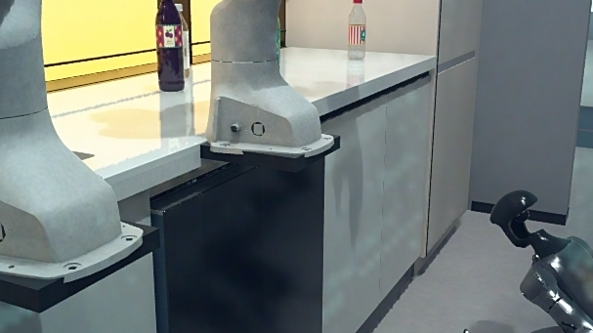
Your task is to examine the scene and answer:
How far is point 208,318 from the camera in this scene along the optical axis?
1194mm

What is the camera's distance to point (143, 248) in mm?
727

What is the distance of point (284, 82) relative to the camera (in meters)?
1.120

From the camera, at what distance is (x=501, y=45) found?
9.937 feet

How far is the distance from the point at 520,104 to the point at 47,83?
213.8 cm

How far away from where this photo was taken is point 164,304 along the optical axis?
1.088 metres

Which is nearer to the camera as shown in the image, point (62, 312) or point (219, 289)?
point (62, 312)

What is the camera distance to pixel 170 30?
4.977 ft

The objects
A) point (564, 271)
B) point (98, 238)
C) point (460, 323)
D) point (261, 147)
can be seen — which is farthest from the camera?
point (460, 323)

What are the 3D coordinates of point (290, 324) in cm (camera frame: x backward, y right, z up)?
(-150.8, -1.3, -35.1)

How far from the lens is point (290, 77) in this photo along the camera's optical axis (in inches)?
70.96

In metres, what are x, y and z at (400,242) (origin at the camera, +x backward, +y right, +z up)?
(-2.249, 0.345, -0.253)

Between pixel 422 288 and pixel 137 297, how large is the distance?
5.307 feet

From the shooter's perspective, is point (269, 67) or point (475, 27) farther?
point (475, 27)

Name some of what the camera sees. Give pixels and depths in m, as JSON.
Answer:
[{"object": "cupboard door", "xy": [402, 249], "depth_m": 2.290}, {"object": "clear water bottle", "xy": [355, 45], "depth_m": 2.172}, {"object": "dark bottle", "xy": [168, 79], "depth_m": 1.546}]

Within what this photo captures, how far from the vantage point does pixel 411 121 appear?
2.192m

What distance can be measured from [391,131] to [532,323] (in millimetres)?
823
